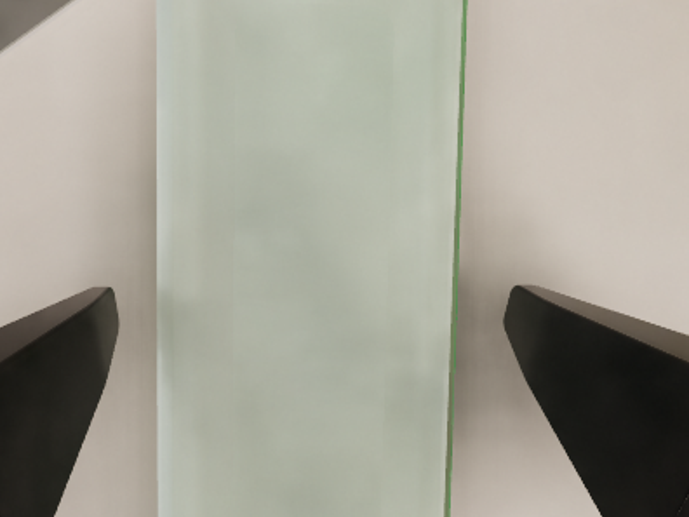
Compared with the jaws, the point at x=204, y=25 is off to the left.
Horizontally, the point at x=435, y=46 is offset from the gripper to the right.
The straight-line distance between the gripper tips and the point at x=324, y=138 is 4 cm.
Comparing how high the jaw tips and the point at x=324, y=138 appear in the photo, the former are lower.
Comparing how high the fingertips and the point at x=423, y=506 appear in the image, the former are higher.
